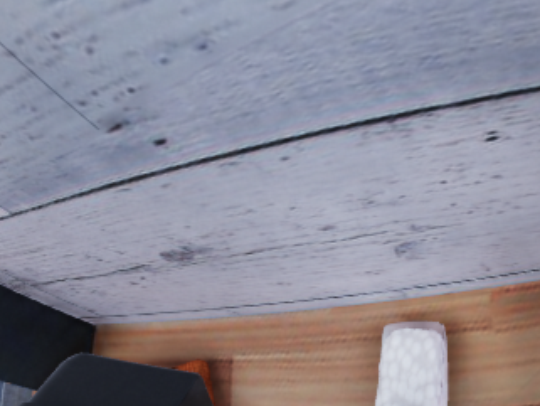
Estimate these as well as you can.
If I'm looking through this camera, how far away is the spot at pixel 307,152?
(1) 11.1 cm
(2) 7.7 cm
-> (1) 11.1 cm
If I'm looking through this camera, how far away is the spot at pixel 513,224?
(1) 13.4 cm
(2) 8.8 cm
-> (1) 13.4 cm
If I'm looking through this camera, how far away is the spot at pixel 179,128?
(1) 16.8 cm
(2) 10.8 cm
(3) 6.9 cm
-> (2) 10.8 cm
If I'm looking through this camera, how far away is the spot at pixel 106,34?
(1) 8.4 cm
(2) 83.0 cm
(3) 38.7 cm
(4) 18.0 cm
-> (1) 8.4 cm
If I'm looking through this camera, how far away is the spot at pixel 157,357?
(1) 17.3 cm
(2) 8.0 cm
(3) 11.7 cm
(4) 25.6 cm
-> (4) 25.6 cm
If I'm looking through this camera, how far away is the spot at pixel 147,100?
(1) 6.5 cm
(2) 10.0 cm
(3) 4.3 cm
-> (2) 10.0 cm
